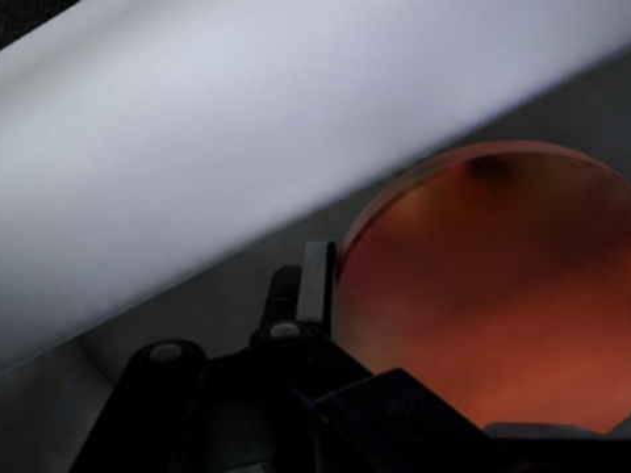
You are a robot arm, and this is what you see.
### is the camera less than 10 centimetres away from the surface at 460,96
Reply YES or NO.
YES

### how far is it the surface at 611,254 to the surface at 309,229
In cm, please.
Approx. 7.9 centimetres

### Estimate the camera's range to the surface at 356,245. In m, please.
Approx. 0.139 metres

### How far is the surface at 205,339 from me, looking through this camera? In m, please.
Approx. 0.202 metres

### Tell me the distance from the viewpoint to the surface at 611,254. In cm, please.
Approx. 13.8 centimetres

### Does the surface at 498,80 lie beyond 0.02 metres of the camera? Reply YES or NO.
YES

